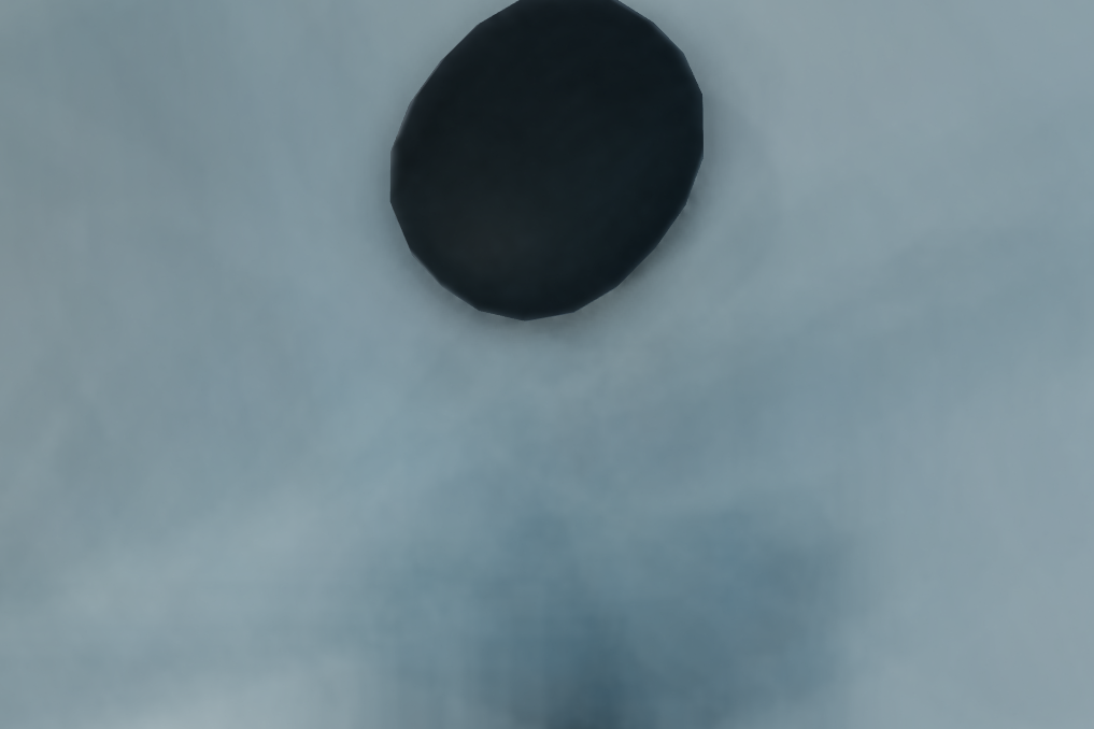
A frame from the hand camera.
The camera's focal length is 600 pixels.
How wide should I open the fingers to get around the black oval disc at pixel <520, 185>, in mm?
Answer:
56
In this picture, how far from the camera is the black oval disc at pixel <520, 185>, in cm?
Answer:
9.4
